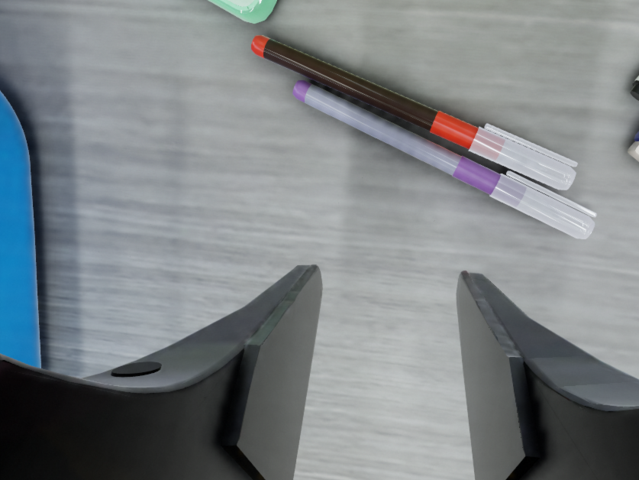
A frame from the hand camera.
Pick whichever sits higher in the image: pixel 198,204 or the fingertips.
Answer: Pixel 198,204
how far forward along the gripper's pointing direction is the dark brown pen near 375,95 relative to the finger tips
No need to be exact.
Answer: About 10 cm
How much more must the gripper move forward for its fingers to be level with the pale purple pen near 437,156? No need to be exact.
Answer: About 8 cm
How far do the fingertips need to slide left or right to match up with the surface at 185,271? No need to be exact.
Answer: Left by 10 cm
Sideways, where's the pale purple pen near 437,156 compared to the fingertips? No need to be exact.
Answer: Right by 2 cm
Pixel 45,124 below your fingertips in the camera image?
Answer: No
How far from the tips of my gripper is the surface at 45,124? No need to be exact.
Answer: About 20 cm
